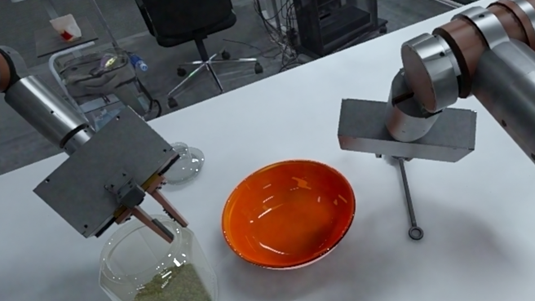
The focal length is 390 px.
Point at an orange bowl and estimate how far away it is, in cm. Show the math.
Location: (271, 233)
Opposite edges: (222, 214), (354, 214)
Apparent size = 354 - 222 = 132 px
Real size ≈ 20.0 cm
Distance = focal length · real size / apparent size = 390 · 20.0 / 132 = 59.1 cm
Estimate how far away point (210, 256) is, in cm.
61.6
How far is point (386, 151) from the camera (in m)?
0.474
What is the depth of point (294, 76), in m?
0.986
